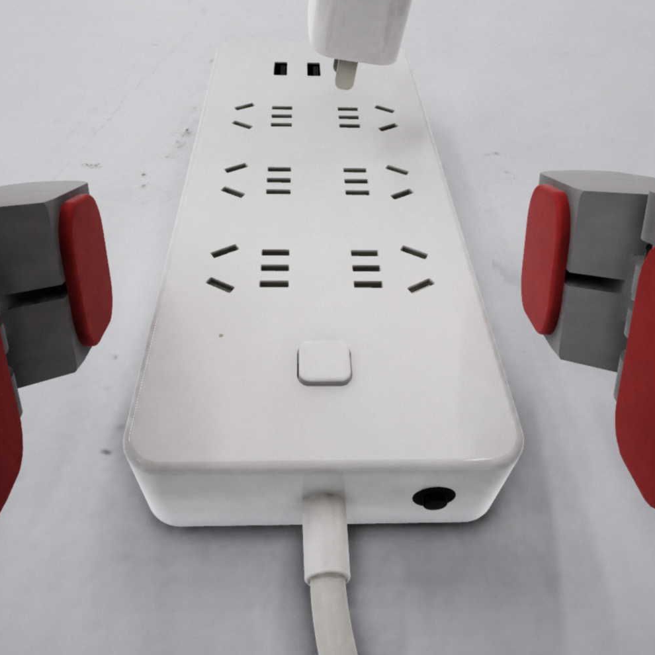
### what's the real distance the spot at pixel (5, 452) to the white power strip at (313, 386)
Tell me briefly.
Close to 2.6 inches.

### How much farther away does the spot at pixel (102, 364) sit than the spot at pixel (622, 437)? Answer in a sentence.
That's about 3.4 inches.

### Looking at this photo, what's the depth of the white power strip at (313, 386)? Tell me briefly.
Approximately 5.0 inches.

### I'd like the distance from the camera to the spot at pixel (5, 452). Tell me briefly.
2.9 inches from the camera.

### Distance of the spot at pixel (317, 543) from the lens? Tell me briefly.
Close to 4.5 inches.

### Order the spot at pixel (421, 458) and the spot at pixel (562, 50) by distance to the camera: which is closest? Answer in a sentence.
The nearer one is the spot at pixel (421, 458).

### depth of the spot at pixel (83, 134)
Answer in a sentence.
It's roughly 9.9 inches from the lens.

### Quick check: how far is the spot at pixel (421, 458) from the spot at pixel (102, 364)? Answer in a sentence.
I'd say 4.0 inches.

